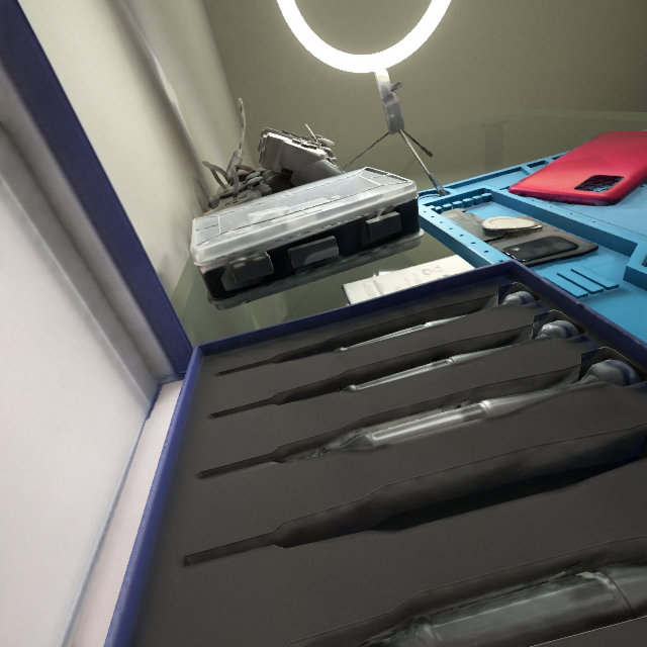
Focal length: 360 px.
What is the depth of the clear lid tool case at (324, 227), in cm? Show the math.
Real span ≈ 15.0 cm
Opposite edges: (197, 267), (418, 198)
Span in pixels = √((418 − 197)² + (267 − 198)²) = 232 px
Distance = focal length × real span / span in pixels = 360 × 15.0 / 232 = 23.3 cm
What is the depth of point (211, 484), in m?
0.106
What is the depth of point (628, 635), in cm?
6.2
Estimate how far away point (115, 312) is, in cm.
16.3
